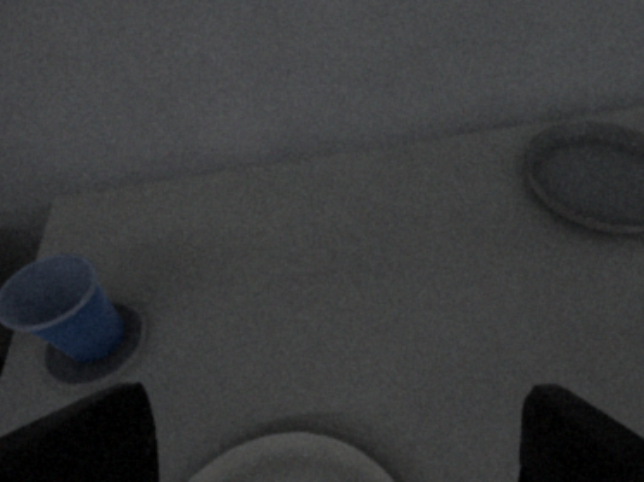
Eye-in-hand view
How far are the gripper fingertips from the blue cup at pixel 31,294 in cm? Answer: 39.4
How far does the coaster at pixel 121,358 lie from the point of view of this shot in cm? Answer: 38.9
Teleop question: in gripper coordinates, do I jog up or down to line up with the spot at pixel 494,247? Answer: down
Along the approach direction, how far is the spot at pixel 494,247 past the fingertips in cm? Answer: 39.3
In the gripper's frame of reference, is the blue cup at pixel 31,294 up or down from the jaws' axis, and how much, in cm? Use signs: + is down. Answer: 7.2
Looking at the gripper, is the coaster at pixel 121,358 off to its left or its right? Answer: left
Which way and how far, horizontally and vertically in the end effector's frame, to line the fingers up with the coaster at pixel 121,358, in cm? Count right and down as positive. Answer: [-21.4, 13.4]
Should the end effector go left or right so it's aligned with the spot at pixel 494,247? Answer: right
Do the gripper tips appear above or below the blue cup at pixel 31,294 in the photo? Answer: below
